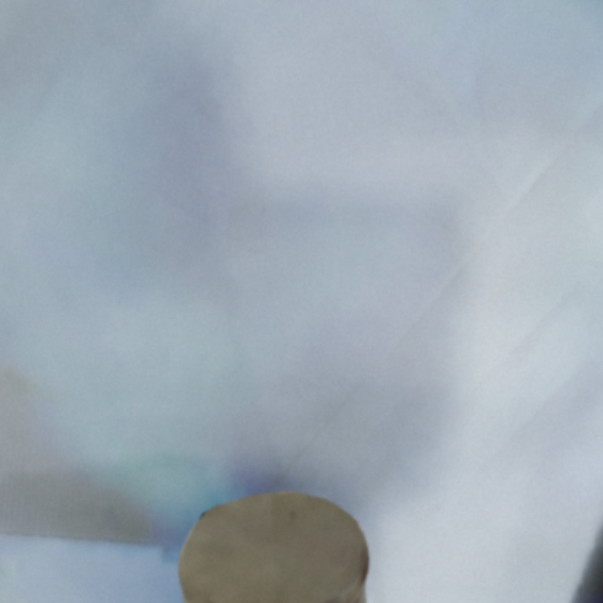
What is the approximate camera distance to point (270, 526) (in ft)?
0.511

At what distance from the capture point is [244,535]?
0.155 m

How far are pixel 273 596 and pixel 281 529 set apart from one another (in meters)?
0.013

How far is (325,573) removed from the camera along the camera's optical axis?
0.487 ft

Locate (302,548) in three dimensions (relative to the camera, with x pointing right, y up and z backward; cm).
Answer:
(0.0, -3.9, -15.2)

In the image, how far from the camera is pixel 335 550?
5.98 inches

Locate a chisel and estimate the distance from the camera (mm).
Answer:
(242,558), 150 mm

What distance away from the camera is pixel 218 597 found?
144 mm

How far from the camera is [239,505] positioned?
0.162m

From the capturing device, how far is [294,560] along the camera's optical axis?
0.492 ft

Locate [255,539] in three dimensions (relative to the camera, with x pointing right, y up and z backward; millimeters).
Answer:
(-7, -38, -154)

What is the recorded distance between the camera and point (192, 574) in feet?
0.488
